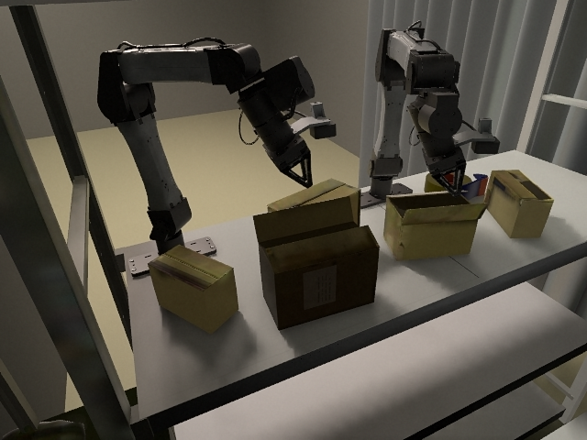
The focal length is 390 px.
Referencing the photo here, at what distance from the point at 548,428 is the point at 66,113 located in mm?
1971

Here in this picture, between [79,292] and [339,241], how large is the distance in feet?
1.38

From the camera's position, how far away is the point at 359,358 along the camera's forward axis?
49.07 inches

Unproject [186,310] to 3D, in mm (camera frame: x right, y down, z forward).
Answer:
(-202, 171, 732)

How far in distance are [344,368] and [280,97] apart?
2.975 ft

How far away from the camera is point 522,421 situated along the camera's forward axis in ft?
4.86

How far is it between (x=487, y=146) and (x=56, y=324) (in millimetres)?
737

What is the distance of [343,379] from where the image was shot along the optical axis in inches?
46.51

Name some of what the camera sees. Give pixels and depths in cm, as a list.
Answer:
- brown cardboard box [323,257]: 68.2 cm

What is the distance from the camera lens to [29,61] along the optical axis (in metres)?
0.71

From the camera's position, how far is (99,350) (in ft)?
1.63

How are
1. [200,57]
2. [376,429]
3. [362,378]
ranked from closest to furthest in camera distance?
[200,57] → [376,429] → [362,378]

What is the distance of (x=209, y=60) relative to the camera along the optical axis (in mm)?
628

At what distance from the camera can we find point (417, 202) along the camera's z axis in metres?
0.90

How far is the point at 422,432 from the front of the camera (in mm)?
1050

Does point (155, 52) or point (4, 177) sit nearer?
point (4, 177)

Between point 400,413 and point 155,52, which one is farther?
point 400,413

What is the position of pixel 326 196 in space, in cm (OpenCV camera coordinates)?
(7.8, -5.4, 90.0)
